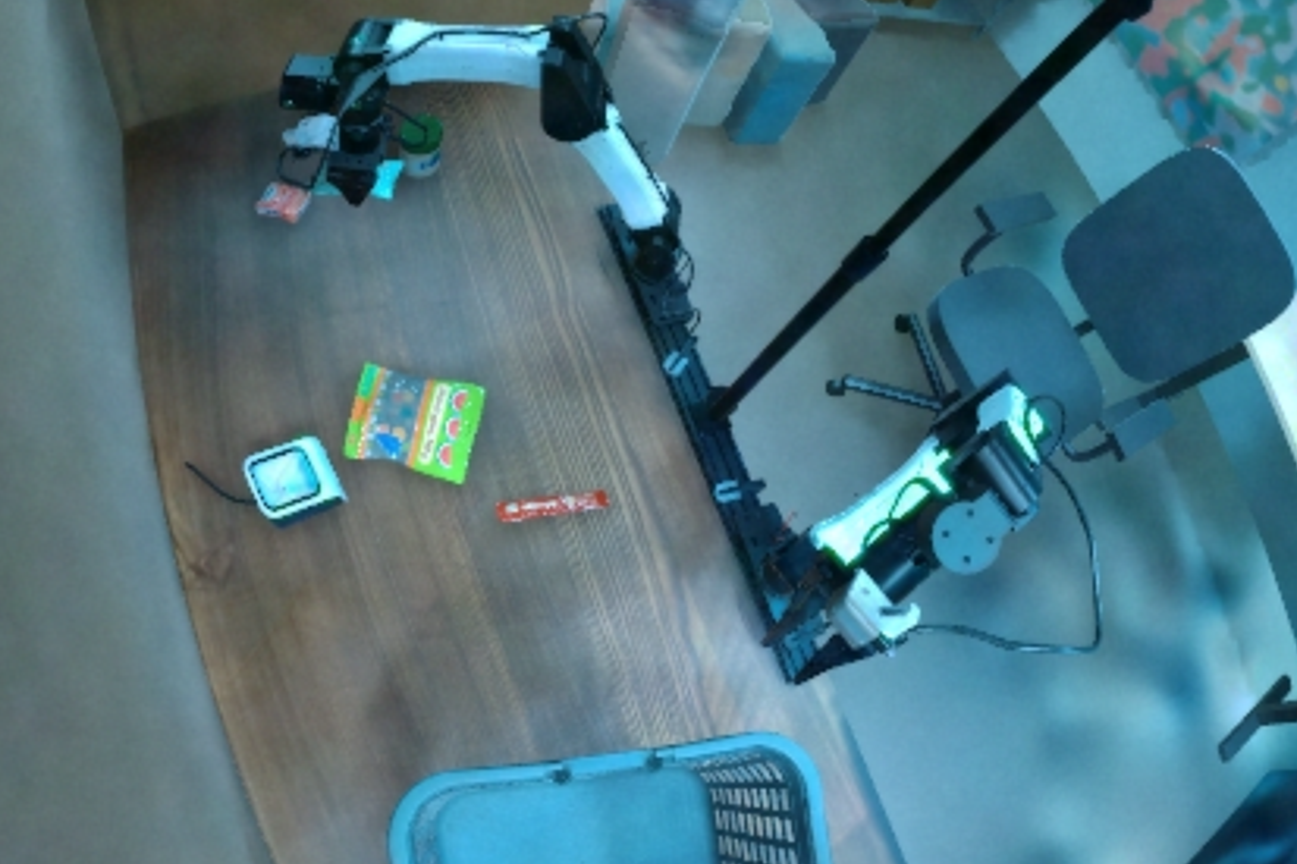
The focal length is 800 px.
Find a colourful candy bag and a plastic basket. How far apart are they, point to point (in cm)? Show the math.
Colourful candy bag: at (434, 413), depth ≈ 100.7 cm
Plastic basket: at (645, 856), depth ≈ 96.6 cm
Difference in the image plane ≈ 64.0 cm
Depth difference = 100.7 − 96.6 = 4.1 cm
Total distance = √(difference in the image plane² + depth difference²) = √(64.0² + 4.1²) = 64.1 cm
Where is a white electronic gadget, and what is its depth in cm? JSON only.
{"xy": [309, 475], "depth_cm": 91.1}
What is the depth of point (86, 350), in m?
0.655
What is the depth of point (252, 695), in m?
0.873
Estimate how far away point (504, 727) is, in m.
0.974
